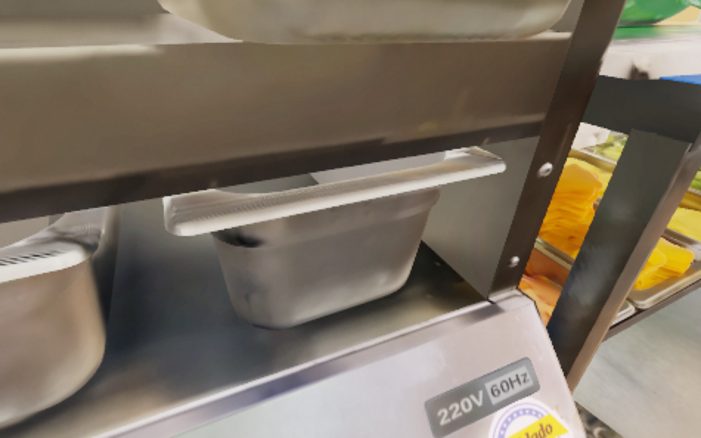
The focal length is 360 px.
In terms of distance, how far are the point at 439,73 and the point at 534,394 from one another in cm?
20.0

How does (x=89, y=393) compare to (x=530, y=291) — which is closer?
(x=89, y=393)

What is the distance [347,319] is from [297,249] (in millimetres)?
71

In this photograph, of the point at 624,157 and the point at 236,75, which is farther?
the point at 624,157

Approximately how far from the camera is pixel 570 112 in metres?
0.183

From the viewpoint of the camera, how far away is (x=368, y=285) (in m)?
0.222

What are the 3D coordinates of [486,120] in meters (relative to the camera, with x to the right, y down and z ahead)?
(0.060, -0.045, 0.161)

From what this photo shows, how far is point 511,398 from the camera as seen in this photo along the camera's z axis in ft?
0.727

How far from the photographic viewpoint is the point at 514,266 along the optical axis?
0.769 feet

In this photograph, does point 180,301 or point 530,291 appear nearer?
point 180,301

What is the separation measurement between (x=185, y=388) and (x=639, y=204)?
0.251m

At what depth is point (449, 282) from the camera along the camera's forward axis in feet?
0.847

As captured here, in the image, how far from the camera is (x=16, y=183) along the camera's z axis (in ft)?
0.315

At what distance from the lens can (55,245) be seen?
0.118 m

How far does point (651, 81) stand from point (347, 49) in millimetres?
158

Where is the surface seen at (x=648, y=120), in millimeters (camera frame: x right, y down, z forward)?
(146, -50, 182)

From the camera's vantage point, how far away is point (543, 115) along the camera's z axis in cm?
17.6
